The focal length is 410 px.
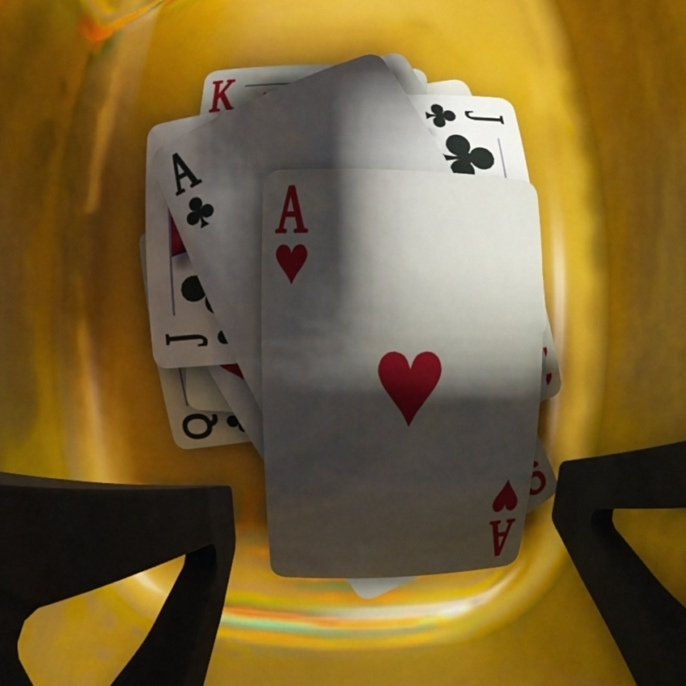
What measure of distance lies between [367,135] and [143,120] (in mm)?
66

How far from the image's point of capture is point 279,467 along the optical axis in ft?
0.254

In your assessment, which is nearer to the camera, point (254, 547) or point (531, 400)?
point (531, 400)

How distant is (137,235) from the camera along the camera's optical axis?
9.4cm

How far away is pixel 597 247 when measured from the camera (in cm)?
9.0

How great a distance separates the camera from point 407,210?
7.5 cm

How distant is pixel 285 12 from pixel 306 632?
0.182 meters

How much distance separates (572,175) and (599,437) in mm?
70

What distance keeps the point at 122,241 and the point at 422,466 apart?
9.2cm

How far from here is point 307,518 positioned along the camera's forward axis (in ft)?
0.257

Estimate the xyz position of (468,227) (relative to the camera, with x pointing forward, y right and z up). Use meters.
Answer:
(0.075, 0.025, 0.023)

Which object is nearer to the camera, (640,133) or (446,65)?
(640,133)

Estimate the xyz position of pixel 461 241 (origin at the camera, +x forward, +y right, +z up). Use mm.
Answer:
(75, 23, 20)

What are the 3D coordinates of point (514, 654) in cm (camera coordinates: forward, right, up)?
(8.3, 4.9, -8.7)

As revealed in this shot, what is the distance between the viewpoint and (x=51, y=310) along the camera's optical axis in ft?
0.280

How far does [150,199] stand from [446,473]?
0.086m

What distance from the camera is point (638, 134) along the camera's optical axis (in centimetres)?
7.0

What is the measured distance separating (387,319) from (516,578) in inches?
3.55

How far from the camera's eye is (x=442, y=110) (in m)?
0.079

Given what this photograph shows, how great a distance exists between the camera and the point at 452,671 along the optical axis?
3.30 inches
